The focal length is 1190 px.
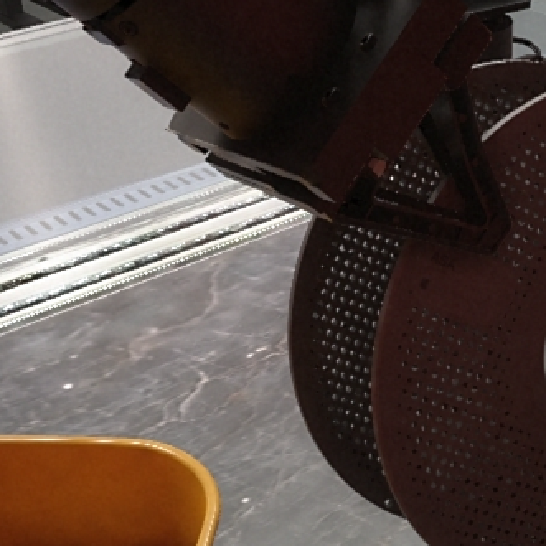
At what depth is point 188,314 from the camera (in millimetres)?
718

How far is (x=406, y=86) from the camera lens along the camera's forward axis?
12.45 inches

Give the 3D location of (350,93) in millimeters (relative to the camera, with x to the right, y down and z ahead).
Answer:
(21, -48, 314)

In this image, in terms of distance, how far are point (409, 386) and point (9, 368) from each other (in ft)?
1.12

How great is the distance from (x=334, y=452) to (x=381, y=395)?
8.1cm

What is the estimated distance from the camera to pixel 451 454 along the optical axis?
16.35 inches

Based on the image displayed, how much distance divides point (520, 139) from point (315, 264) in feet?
0.31

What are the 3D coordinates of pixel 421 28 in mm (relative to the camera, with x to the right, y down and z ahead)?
(39, -65, 314)

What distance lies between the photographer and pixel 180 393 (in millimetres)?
644

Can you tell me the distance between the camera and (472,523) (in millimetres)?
427

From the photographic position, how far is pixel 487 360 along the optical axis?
0.41 meters

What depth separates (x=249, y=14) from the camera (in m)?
0.32

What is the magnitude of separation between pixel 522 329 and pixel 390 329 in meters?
0.06

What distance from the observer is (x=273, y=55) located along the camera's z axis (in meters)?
0.32

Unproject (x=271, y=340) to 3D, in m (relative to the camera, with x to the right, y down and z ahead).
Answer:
(-0.001, 0.039, 0.683)

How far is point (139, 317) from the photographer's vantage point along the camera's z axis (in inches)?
28.33
